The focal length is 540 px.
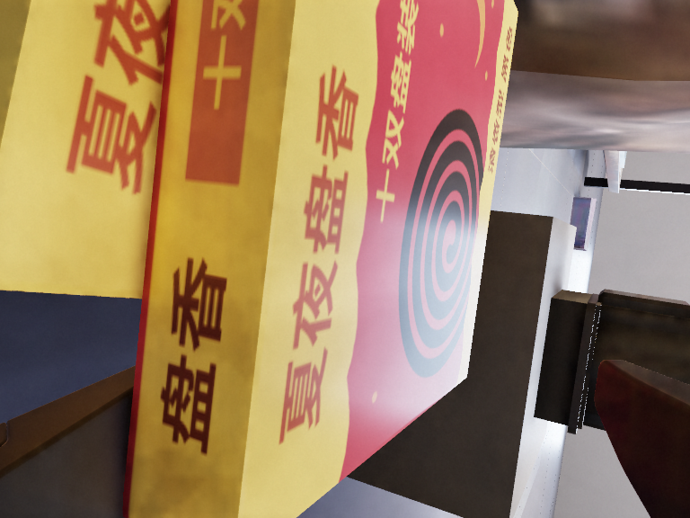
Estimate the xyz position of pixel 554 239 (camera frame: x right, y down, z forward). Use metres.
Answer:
(0.095, -0.009, 0.243)

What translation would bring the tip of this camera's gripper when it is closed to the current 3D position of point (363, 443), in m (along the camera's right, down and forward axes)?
(-0.005, 0.014, 0.005)

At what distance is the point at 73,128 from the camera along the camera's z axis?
0.07 metres

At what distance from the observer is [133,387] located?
0.09 meters

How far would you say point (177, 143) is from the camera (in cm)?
8.2

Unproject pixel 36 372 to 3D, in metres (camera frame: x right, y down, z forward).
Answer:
(-0.081, 0.030, 0.145)

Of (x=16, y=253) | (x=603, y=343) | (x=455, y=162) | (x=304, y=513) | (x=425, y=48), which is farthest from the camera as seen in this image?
(x=304, y=513)

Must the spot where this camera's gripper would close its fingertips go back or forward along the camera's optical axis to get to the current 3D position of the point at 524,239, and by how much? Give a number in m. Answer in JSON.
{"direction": "forward", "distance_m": 0.121}

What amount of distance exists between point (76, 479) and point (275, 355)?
32mm

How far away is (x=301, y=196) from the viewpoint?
0.08m

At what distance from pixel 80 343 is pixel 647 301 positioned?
0.803ft

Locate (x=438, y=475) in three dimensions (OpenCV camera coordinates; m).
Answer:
(0.044, 0.100, 0.251)

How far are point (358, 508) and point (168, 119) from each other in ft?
1.12

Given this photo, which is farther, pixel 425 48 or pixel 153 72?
pixel 425 48

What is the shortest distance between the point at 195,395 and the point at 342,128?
0.155 feet

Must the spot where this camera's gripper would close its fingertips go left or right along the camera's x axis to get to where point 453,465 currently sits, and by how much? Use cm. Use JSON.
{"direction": "right", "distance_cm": 4.1}

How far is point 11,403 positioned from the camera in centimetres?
14.0

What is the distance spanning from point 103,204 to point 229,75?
2.6 cm

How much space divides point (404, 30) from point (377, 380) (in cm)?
7.2

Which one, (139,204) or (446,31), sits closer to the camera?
(139,204)

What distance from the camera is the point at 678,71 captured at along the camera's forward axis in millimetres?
246

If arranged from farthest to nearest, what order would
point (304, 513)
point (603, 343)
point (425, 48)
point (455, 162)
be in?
point (304, 513) → point (603, 343) → point (455, 162) → point (425, 48)

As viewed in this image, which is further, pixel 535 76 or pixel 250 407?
pixel 535 76

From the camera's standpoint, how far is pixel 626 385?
0.320 feet

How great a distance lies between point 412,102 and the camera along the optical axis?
0.11m

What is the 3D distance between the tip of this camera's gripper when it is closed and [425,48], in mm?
71

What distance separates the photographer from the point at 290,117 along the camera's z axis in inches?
2.95
